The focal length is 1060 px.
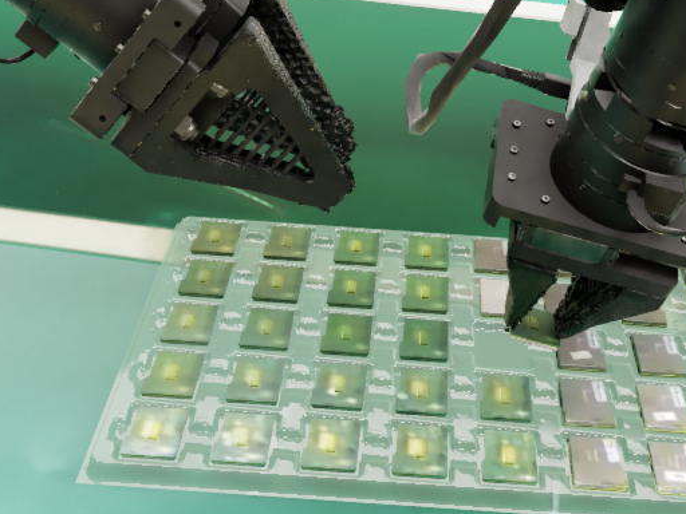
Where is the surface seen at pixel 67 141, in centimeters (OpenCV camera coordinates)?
(-18.3, -7.7, 71.8)

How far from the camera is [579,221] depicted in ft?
1.346

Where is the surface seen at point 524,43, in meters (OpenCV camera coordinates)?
(0.151, -0.178, 0.879)

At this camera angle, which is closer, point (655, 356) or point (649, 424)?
point (649, 424)

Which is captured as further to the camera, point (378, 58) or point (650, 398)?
point (378, 58)

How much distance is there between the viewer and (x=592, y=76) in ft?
1.293

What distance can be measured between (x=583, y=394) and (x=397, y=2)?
1.748 ft

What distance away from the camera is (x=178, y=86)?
0.380 m

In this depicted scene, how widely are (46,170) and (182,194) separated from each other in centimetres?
9.2

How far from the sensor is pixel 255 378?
50.4 centimetres

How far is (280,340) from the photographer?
0.529m

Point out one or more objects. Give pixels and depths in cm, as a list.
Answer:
- circuit module [541,321]: 50.6 cm

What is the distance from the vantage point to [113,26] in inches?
15.27

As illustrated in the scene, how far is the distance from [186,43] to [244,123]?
36 millimetres

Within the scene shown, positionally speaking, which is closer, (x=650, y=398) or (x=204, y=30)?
(x=204, y=30)

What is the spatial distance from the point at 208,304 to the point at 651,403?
0.229 metres

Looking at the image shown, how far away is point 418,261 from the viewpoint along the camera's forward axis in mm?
589

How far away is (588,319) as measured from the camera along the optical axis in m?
0.464
